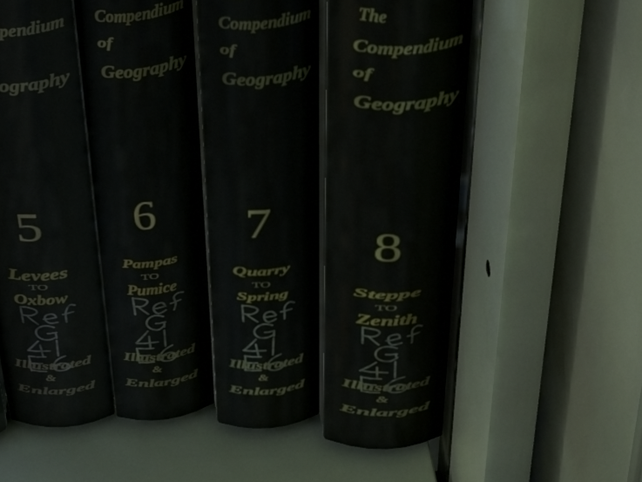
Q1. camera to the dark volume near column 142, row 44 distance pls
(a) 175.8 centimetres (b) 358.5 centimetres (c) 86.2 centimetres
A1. c

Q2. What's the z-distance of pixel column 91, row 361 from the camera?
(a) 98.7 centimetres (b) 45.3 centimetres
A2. a

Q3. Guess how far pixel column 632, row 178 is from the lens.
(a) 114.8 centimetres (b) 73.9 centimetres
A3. b

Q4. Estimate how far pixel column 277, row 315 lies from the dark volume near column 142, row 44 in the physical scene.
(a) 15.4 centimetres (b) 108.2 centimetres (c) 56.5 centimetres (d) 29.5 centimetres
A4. a

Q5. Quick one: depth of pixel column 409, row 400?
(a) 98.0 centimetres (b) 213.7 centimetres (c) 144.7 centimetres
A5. a

